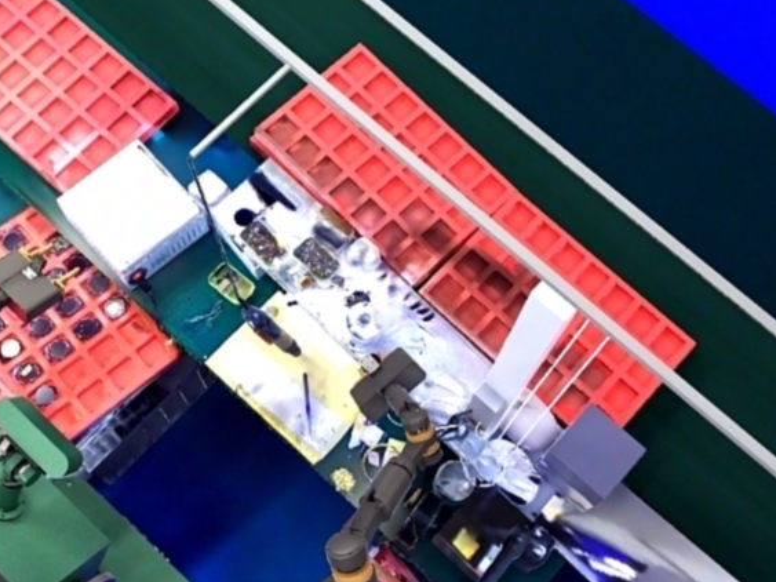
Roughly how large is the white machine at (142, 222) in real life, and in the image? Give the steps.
True size ≈ 25.4 cm
Edges: (95, 169), (174, 258)
Apparent size = √((174 - 95)² + (258 - 169)²) = 119 px
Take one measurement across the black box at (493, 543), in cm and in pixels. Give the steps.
True size ≈ 17.5 cm
Edges: (466, 575), (522, 511)
Apparent size = √((522 - 466)² + (575 - 511)²) = 85 px
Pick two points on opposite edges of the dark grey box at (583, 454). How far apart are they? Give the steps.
True size ≈ 13.7 cm
Edges: (559, 434), (617, 484)
Apparent size = √((617 - 559)² + (484 - 434)²) = 77 px
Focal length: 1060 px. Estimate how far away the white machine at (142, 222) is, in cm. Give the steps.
Depth = focal length · true size / apparent size = 1060 · 25.4 / 119 = 226.3 cm
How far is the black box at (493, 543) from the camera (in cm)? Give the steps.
Depth = focal length · true size / apparent size = 1060 · 17.5 / 85 = 218.2 cm
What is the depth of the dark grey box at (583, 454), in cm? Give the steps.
Depth = focal length · true size / apparent size = 1060 · 13.7 / 77 = 188.6 cm
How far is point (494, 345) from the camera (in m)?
2.268
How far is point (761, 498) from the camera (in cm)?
224.7
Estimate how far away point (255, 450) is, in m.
2.920
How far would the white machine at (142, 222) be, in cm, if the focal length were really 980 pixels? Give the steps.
Depth = focal length · true size / apparent size = 980 · 25.4 / 119 = 209.2 cm
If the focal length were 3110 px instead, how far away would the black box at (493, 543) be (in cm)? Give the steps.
Depth = focal length · true size / apparent size = 3110 · 17.5 / 85 = 640.3 cm
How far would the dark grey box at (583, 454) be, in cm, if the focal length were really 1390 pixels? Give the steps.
Depth = focal length · true size / apparent size = 1390 · 13.7 / 77 = 247.3 cm
